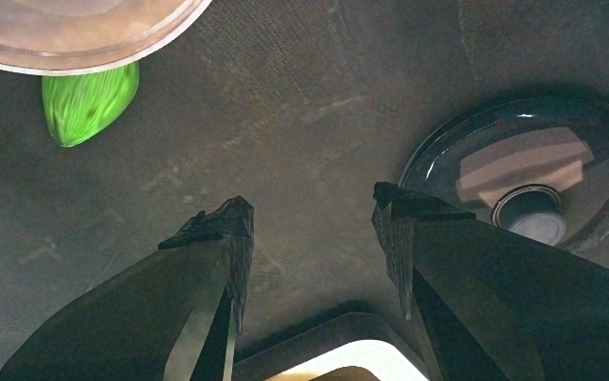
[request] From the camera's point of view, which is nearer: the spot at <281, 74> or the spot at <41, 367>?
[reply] spot at <41, 367>
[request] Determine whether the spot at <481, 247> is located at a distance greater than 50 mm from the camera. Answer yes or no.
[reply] Yes.
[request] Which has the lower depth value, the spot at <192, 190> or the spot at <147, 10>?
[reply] spot at <147, 10>
